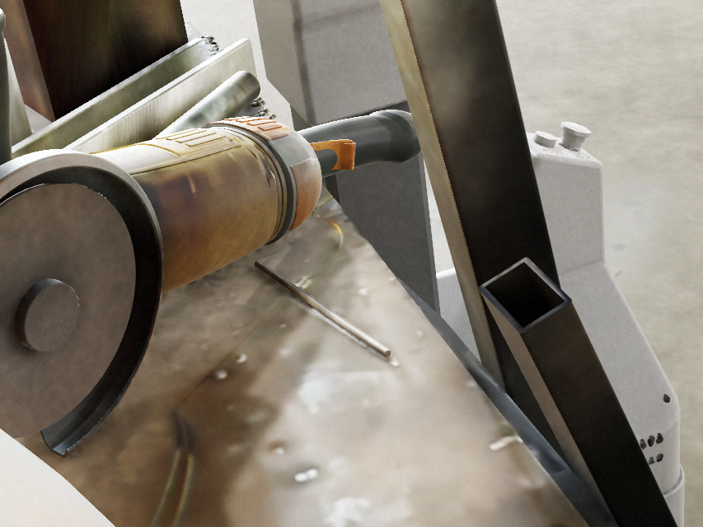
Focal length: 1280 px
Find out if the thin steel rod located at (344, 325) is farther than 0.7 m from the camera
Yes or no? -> Yes
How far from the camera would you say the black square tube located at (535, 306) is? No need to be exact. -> That's 0.67 m.
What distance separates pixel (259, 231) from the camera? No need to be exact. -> Roughly 0.91 m from the viewpoint.
